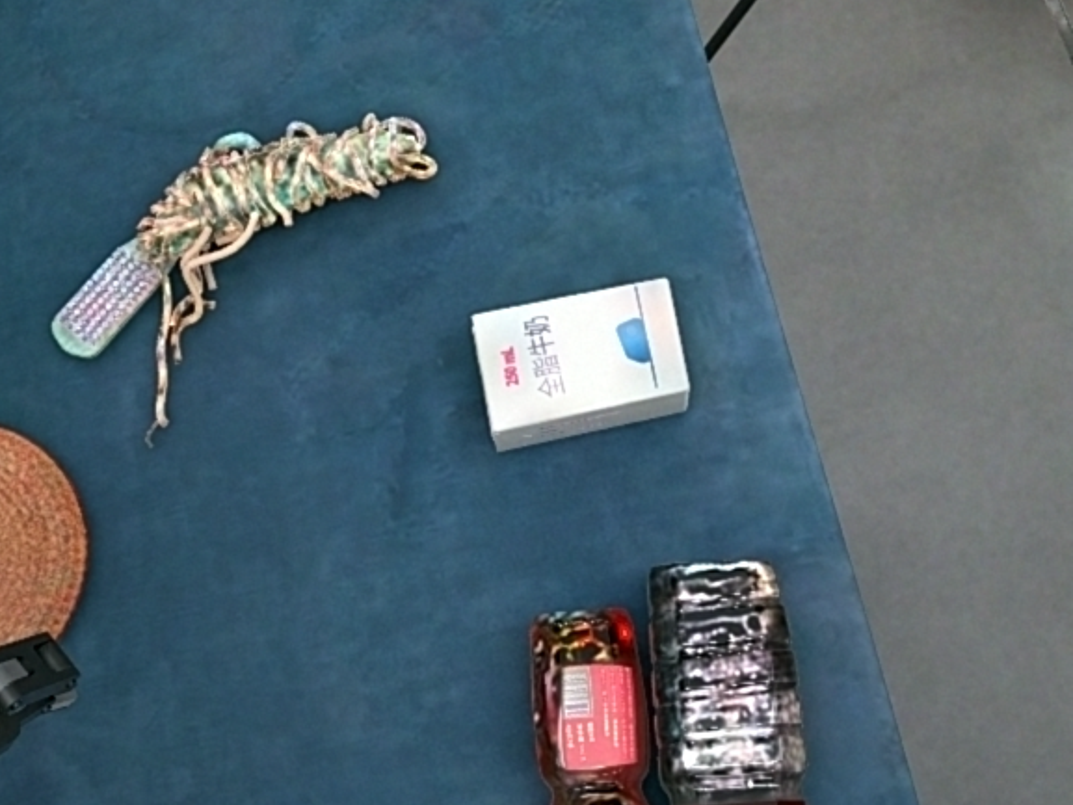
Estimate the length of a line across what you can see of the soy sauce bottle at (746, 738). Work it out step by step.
True size ≈ 6.8 cm
Endpoints: (658, 748), (801, 733)
Apparent size = √((801 - 658)² + (748 - 733)²) = 144 px
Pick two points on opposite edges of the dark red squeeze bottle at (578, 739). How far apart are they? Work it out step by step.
True size ≈ 5.5 cm
Endpoints: (535, 743), (648, 733)
Apparent size = √((648 - 535)² + (743 - 733)²) = 113 px
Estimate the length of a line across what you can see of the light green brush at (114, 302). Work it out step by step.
True size ≈ 3.2 cm
Endpoints: (89, 280), (130, 317)
Apparent size = √((130 - 89)² + (317 - 280)²) = 55 px
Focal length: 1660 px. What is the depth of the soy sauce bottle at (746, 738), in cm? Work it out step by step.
Distance = focal length · true size / apparent size = 1660 · 6.8 / 144 = 78.4 cm
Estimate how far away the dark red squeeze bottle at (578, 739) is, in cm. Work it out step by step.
Distance = focal length · true size / apparent size = 1660 · 5.5 / 113 = 80.8 cm
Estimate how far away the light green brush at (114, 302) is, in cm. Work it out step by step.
Distance = focal length · true size / apparent size = 1660 · 3.2 / 55 = 96.6 cm
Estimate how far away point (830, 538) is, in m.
0.871
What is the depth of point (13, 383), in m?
0.938
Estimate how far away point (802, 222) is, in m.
1.703
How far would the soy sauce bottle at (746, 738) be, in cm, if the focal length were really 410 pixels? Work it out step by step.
Distance = focal length · true size / apparent size = 410 · 6.8 / 144 = 19.4 cm
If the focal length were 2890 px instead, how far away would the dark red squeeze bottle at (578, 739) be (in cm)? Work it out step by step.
Distance = focal length · true size / apparent size = 2890 · 5.5 / 113 = 140.7 cm
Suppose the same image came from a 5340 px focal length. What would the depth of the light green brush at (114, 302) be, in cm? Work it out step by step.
Distance = focal length · true size / apparent size = 5340 · 3.2 / 55 = 310.7 cm
